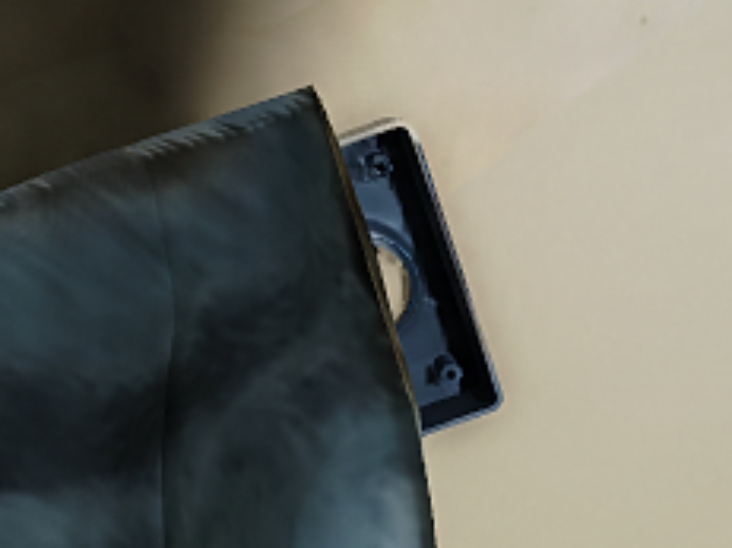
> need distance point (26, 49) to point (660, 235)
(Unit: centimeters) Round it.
17
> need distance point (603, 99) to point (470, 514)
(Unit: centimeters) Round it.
12
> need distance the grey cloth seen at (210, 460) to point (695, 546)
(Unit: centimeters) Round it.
18
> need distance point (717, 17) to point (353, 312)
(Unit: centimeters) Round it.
17
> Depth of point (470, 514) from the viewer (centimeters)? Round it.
34
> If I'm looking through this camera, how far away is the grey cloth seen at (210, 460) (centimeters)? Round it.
21
